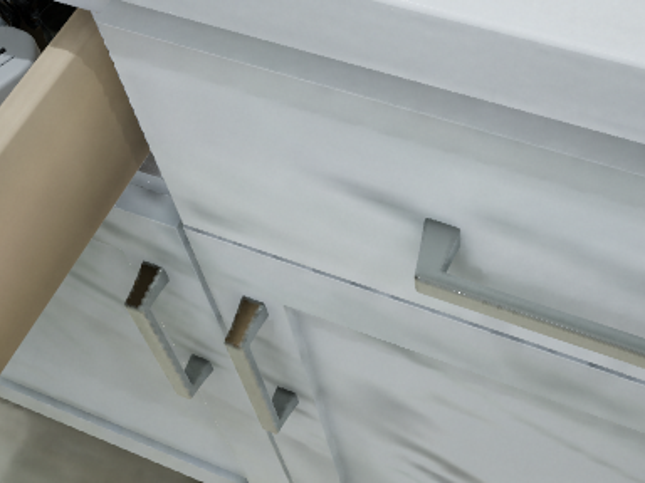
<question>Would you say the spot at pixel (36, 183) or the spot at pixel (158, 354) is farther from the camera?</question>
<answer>spot at pixel (158, 354)</answer>
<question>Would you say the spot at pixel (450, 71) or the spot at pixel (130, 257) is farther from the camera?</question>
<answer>spot at pixel (130, 257)</answer>
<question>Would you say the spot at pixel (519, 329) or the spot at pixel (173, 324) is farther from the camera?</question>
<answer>spot at pixel (173, 324)</answer>
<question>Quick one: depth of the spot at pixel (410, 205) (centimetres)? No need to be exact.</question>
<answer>46</answer>
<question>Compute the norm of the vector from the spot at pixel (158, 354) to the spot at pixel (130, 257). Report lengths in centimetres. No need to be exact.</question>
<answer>8</answer>
